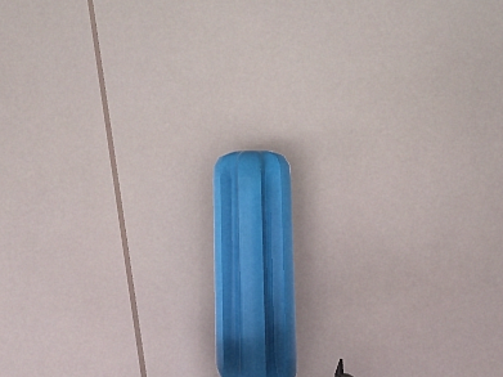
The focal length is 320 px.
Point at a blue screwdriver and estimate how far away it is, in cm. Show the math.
Location: (250, 301)
Opposite edges: (215, 339), (295, 338)
Size in pixels = √((295 - 215)² + (339 - 338)²) = 80 px
Physical size ≈ 2.4 cm
Depth = focal length × physical size / size in pixels = 320 × 2.4 / 80 = 9.6 cm
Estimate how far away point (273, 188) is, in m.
0.095
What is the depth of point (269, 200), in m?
0.095
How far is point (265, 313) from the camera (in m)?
0.091
